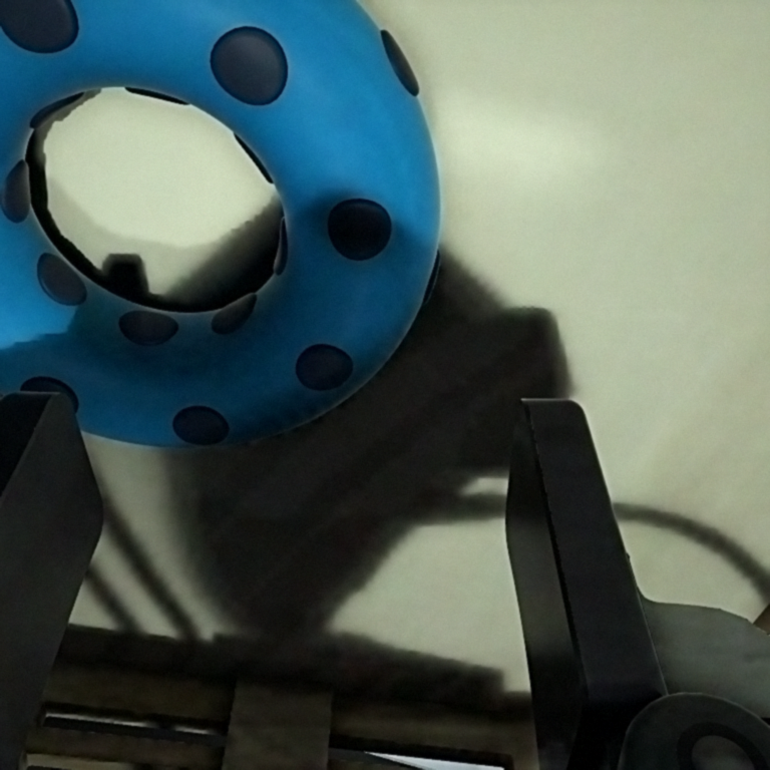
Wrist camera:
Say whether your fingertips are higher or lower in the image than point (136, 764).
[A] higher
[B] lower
A
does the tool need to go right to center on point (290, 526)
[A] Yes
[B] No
B
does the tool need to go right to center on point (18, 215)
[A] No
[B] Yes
A
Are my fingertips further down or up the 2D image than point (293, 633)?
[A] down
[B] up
B
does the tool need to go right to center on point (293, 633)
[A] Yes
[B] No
B
